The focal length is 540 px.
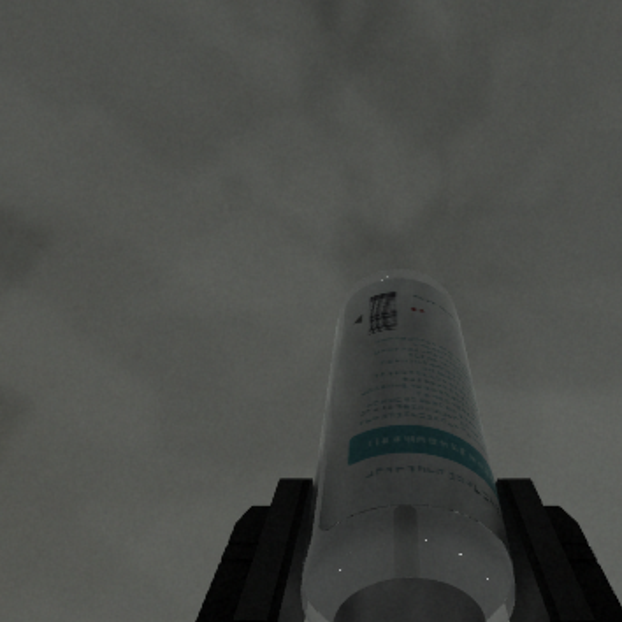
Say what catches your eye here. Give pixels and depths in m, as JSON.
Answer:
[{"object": "white spray bottle", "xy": [413, 517], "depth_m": 0.098}]

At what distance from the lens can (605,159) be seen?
181 mm

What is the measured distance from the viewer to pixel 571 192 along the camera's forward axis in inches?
7.49

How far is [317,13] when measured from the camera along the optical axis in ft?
0.551

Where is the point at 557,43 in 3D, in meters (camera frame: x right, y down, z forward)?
(0.085, -0.092, 0.161)

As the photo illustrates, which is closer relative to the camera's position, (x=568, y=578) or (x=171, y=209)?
(x=568, y=578)

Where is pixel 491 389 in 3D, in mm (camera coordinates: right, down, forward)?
(84, 32, 246)

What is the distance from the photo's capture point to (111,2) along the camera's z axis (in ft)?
0.578

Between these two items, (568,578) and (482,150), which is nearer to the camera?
(568,578)

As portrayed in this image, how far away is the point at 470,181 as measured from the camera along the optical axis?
194 millimetres

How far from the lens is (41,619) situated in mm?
374

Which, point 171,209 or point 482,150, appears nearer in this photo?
point 482,150

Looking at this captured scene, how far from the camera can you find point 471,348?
0.773ft

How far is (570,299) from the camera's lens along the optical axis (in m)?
0.216

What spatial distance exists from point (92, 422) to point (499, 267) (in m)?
0.201

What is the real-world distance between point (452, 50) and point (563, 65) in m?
0.039

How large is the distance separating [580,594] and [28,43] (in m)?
0.219

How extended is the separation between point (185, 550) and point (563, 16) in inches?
12.38
